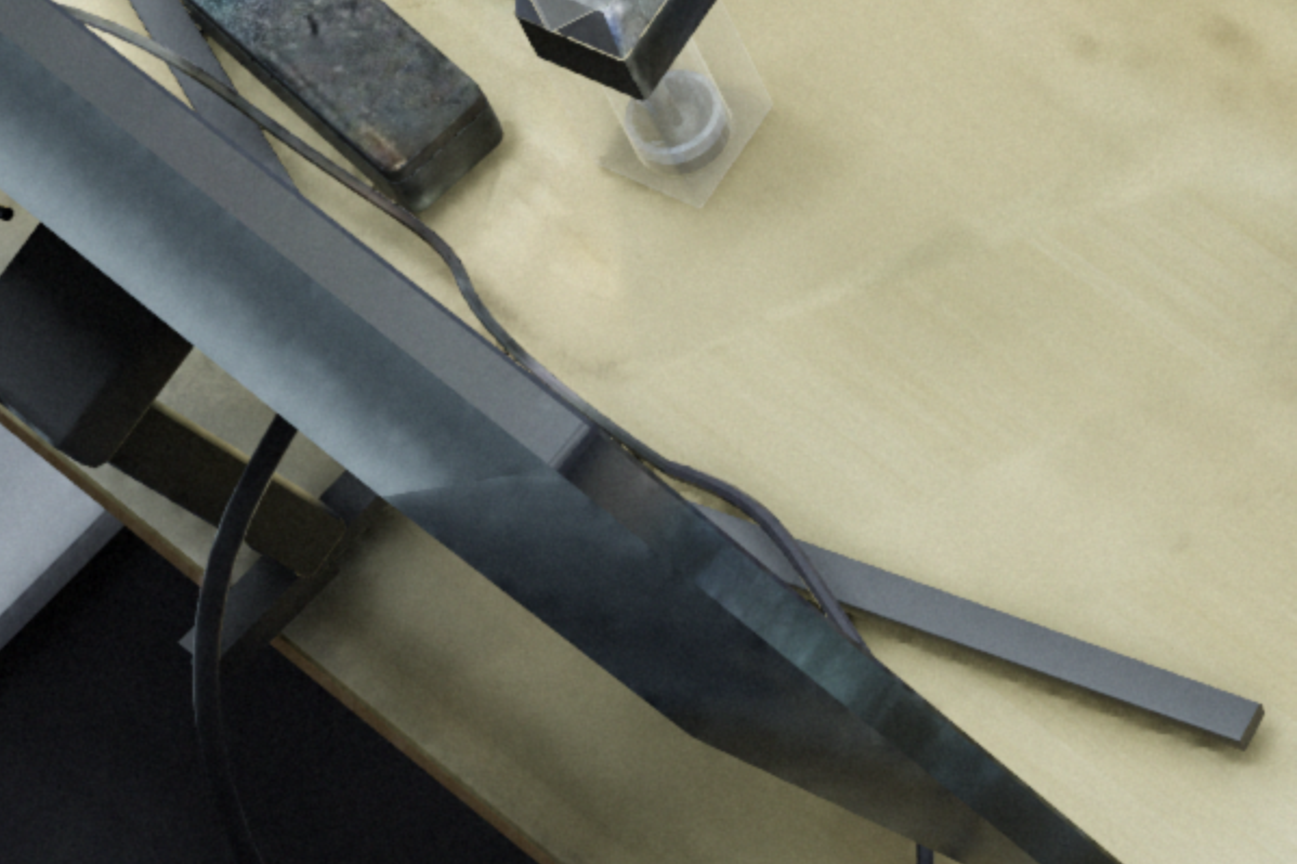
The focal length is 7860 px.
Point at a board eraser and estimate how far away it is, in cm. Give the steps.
Position in the image: (414, 118)
Opposite edges: (290, 108), (385, 3)
Span in the image = sqrt((385 - 290)^2 + (108 - 3)^2) = 142 px
Actual span ≈ 4.9 cm
Distance = focal length * actual span / span in the image = 7860 * 4.9 / 142 = 271.2 cm
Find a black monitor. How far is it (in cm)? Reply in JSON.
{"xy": [85, 148], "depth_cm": 212.2}
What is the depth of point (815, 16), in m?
2.63
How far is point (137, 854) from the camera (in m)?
3.50
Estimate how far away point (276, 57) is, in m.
2.65
